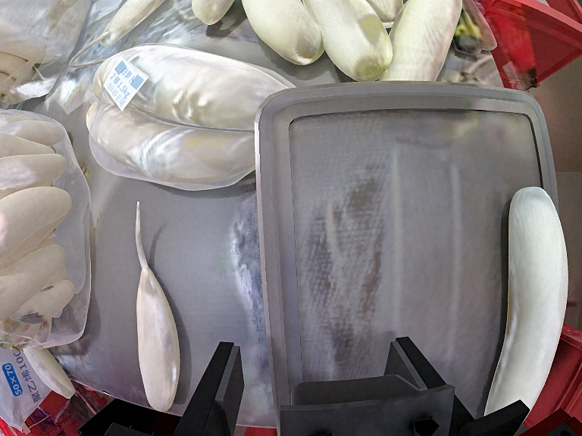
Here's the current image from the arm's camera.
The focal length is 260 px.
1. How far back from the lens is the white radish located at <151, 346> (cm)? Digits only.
23.2
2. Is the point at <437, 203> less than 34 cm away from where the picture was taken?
yes
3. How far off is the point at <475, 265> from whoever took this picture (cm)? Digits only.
14.9
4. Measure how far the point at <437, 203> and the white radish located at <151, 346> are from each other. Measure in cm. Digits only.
30.1
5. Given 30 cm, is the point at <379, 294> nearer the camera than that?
yes
